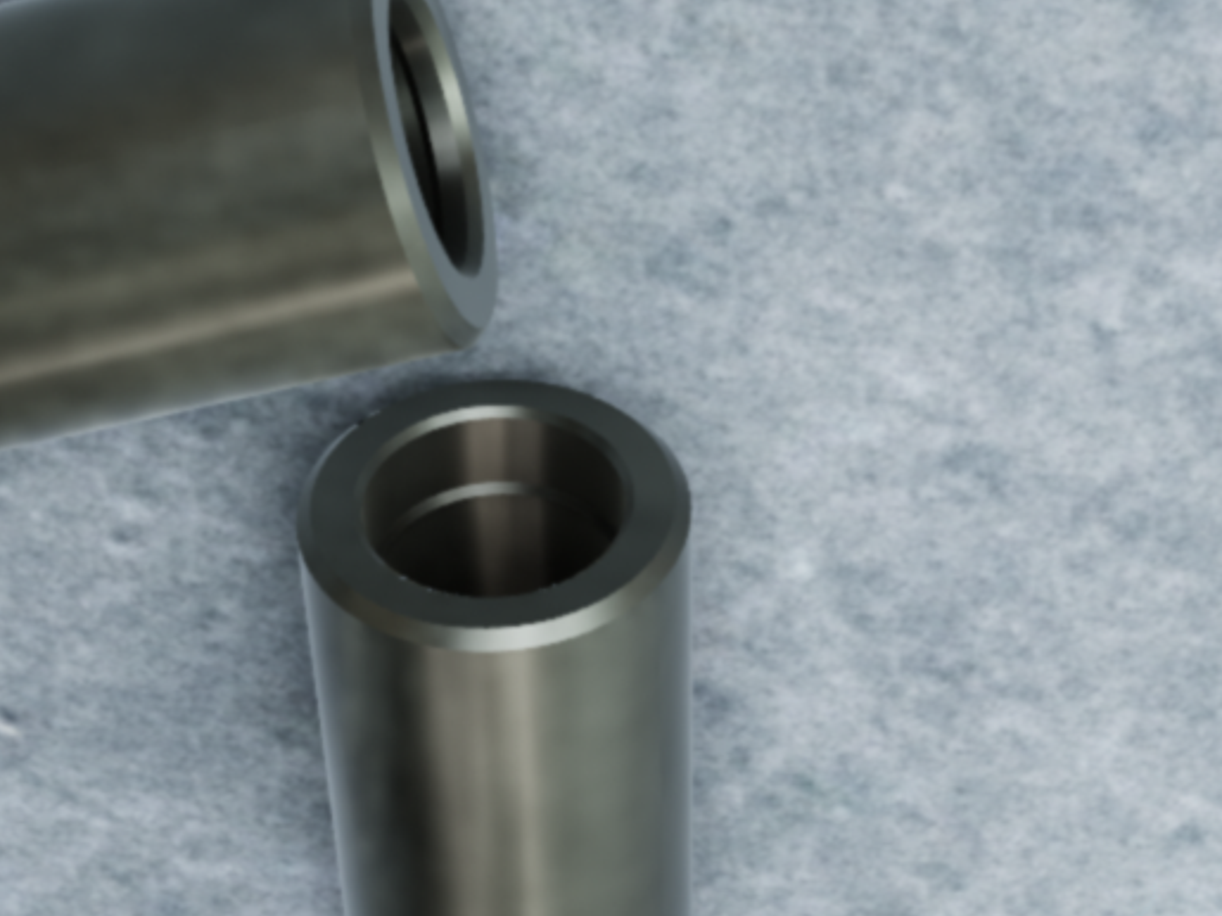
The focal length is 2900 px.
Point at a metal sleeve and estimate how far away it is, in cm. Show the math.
Pixel: (489, 670)
Opposite edges: (325, 752), (692, 752)
Span in pixels = 692 - 325 = 367 px
Physical span ≈ 1.7 cm
Depth = focal length · physical span / span in pixels = 2900 · 1.7 / 367 = 13.4 cm
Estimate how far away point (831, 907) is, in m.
0.17
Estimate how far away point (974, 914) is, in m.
0.17
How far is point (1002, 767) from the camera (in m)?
0.16
